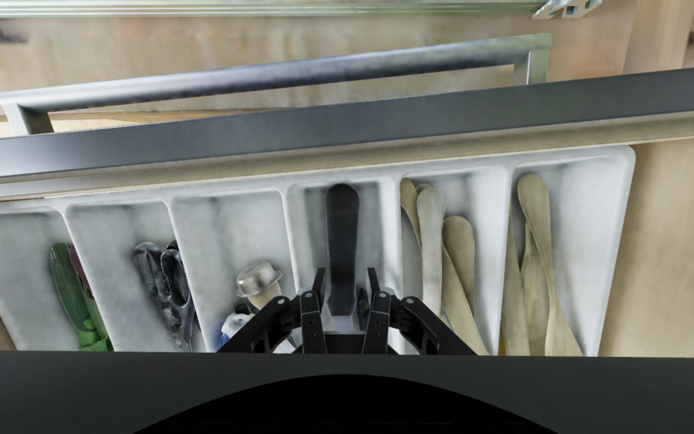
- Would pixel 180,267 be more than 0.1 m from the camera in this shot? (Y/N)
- Y.
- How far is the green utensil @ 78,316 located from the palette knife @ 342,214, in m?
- I get 0.324 m.
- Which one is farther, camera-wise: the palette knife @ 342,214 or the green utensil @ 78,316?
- Farther: the green utensil
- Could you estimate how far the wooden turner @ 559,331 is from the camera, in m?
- 0.198 m.
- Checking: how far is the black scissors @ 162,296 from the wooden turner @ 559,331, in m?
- I get 0.409 m.
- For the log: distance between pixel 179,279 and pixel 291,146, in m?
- About 0.213 m.
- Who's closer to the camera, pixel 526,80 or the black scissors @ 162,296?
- Looks like pixel 526,80.
